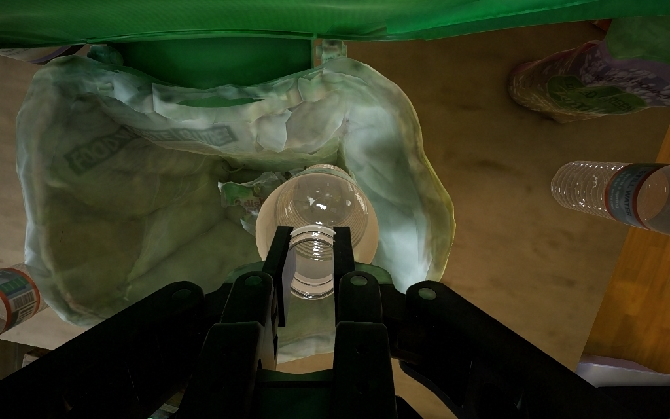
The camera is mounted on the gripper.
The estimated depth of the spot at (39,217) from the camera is 21.6cm.
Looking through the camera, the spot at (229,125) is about 20.9cm away.
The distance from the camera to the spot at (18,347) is 125.0cm.
